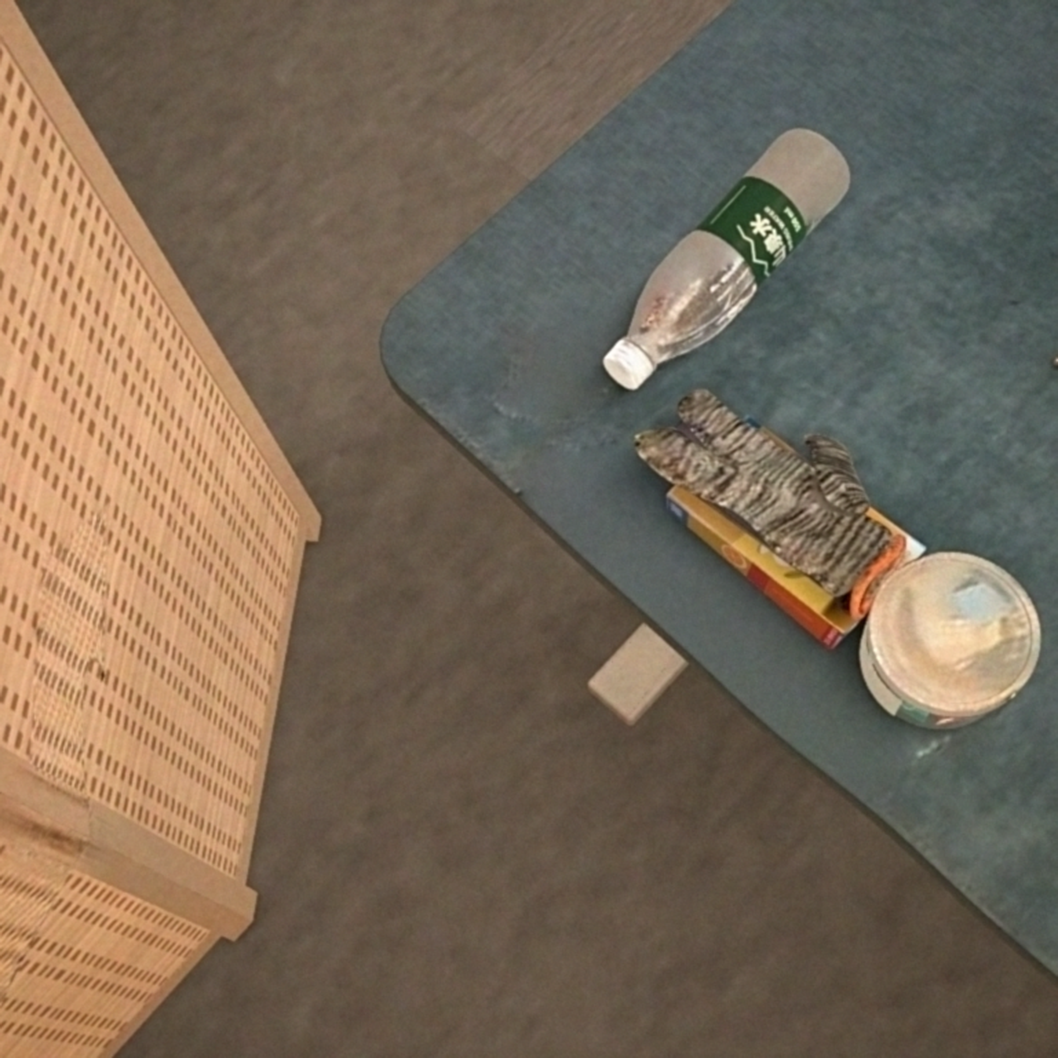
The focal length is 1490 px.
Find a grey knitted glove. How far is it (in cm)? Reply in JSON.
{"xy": [856, 546], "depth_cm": 94.8}
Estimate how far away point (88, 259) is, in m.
1.188
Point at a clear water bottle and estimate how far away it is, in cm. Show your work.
Position in the image: (707, 281)
Opposite edges: (640, 351), (832, 144)
Size in pixels = sqrt((832 - 640)^2 + (351 - 144)^2) = 282 px
Physical size ≈ 20.7 cm
Distance from the camera = focal length * physical size / size in pixels = 1490 * 20.7 / 282 = 109.4 cm
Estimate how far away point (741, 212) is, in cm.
105.2
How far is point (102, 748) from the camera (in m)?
1.274
